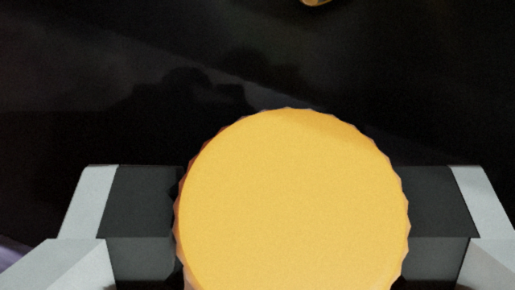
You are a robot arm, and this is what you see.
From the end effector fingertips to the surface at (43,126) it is 272 millimetres.
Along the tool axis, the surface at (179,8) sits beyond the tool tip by 269 millimetres.
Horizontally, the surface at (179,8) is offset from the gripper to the left.
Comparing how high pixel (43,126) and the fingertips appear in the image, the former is higher.
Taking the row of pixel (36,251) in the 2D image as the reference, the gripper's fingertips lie above it.
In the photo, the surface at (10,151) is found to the left of the gripper.
